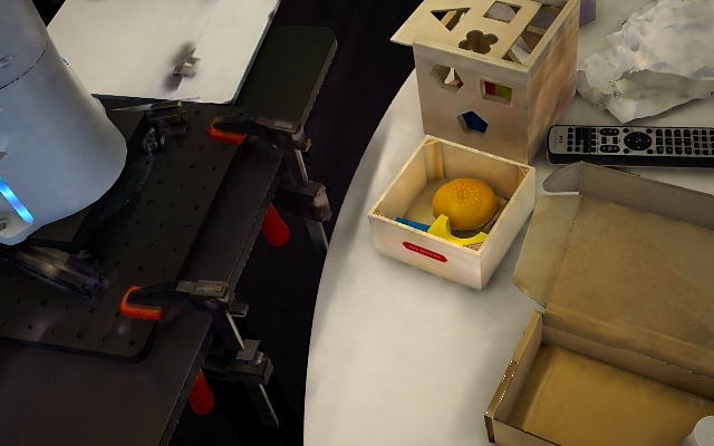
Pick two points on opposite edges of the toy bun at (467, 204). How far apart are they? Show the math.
Actual size ≈ 7.0 cm
Edges: (432, 204), (496, 204)
Size in pixels = 496 - 432 = 64 px
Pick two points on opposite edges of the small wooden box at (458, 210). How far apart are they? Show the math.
Actual size ≈ 14.8 cm
Edges: (389, 184), (517, 233)
Size in pixels = √((517 - 389)² + (233 - 184)²) = 137 px
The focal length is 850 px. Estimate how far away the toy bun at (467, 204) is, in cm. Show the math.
Distance = focal length × actual size / size in pixels = 850 × 7.0 / 64 = 93.0 cm
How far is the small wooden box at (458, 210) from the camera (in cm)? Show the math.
Distance = focal length × actual size / size in pixels = 850 × 14.8 / 137 = 91.8 cm
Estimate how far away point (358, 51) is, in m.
2.391
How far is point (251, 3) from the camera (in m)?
1.018
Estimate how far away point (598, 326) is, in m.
0.785
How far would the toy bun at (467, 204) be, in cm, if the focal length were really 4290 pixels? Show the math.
Distance = focal length × actual size / size in pixels = 4290 × 7.0 / 64 = 469.2 cm
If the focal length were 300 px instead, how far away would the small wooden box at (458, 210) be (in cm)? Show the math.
Distance = focal length × actual size / size in pixels = 300 × 14.8 / 137 = 32.4 cm
